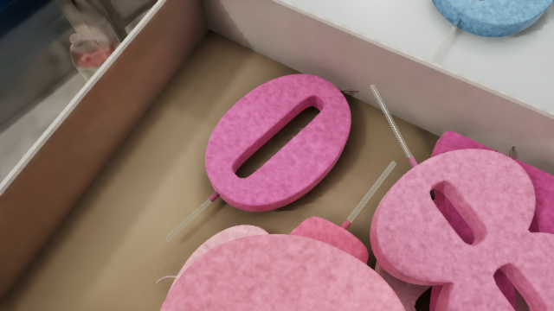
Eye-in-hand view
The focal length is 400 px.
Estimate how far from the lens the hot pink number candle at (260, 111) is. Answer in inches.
7.2 in
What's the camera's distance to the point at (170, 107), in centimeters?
19.7 cm
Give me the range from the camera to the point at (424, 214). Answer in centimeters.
14.3 cm
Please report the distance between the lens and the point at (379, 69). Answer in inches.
6.8 in
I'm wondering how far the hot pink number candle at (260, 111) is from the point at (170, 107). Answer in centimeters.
4.7 cm
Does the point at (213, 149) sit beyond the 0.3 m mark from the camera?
no
